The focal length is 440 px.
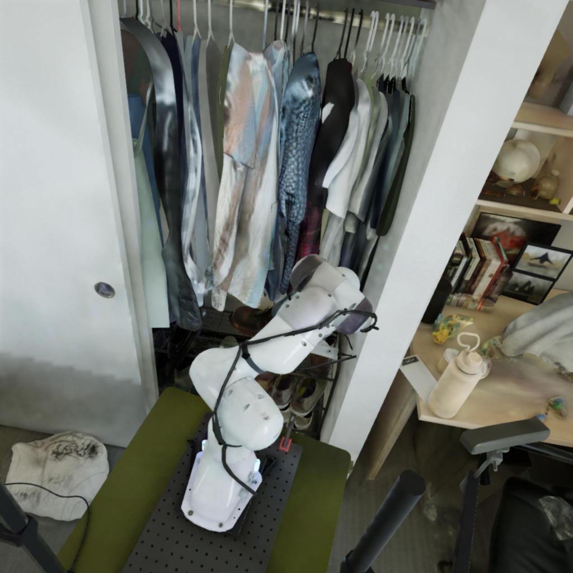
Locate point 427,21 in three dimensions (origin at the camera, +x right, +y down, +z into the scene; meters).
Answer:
(0.387, -0.725, 1.197)

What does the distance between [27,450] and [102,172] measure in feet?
4.413

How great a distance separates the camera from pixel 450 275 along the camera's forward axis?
1693 mm

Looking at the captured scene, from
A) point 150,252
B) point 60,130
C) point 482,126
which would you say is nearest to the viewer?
point 482,126

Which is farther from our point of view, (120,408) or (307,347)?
(120,408)

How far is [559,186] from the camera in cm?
149.1

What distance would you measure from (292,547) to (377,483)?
1041mm

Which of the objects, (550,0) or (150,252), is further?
(150,252)

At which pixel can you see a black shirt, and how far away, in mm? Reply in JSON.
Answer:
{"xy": [330, 115], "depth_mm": 1147}

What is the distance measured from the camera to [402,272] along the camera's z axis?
1.136m

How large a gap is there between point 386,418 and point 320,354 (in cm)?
61.3

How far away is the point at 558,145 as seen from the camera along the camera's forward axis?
153.5 cm

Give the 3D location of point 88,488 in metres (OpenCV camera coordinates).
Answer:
(-0.795, 0.813, 1.758)

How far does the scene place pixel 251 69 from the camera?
1003mm

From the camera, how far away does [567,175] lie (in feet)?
4.763

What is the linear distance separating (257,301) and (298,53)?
843 millimetres

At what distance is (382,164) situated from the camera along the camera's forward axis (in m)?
1.140

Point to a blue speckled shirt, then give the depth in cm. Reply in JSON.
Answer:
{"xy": [300, 107], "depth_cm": 112.6}

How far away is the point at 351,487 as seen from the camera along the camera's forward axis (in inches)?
77.88

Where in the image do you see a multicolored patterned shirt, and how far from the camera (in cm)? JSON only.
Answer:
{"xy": [259, 159], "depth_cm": 116.0}
